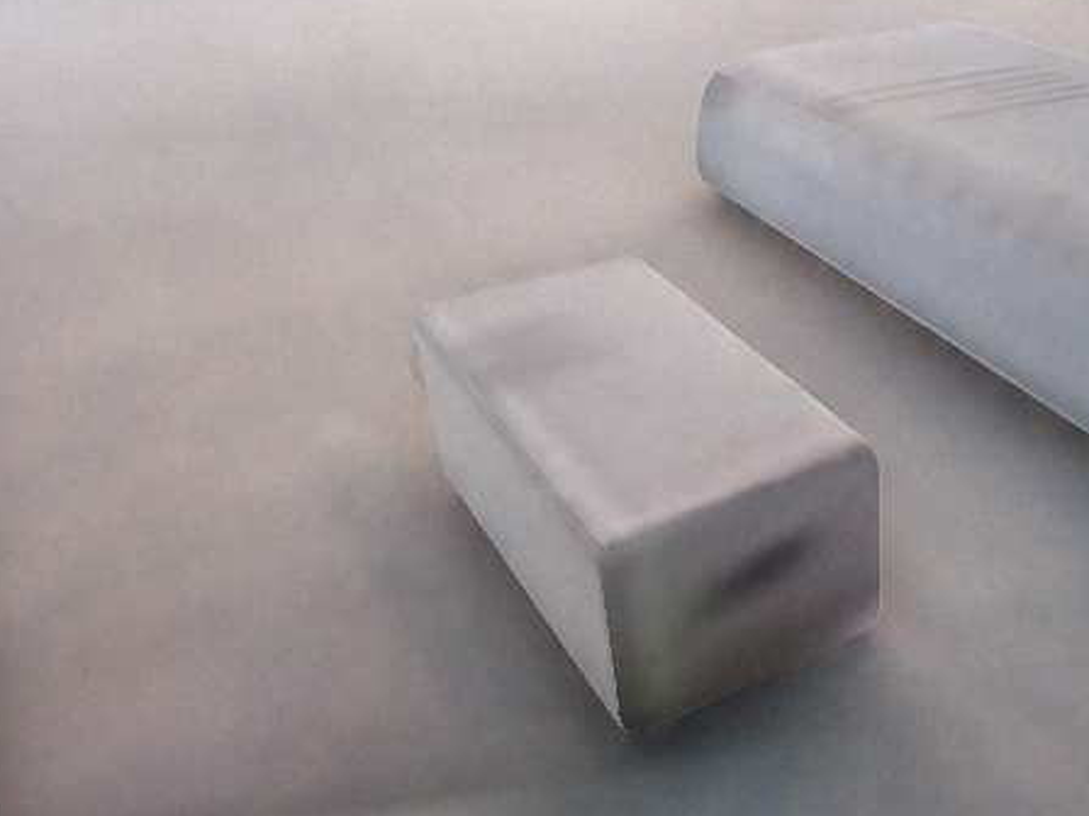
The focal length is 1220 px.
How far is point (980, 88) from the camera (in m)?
0.225
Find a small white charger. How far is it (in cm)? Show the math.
Location: (632, 415)
Edges: (507, 564), (782, 375)
Size in the image = sqrt((782 - 507)^2 + (564 - 375)^2) = 334 px
Real size ≈ 3.9 cm
Depth = focal length * real size / size in the image = 1220 * 3.9 / 334 = 14.2 cm
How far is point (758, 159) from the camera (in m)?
0.236
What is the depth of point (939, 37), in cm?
26.1
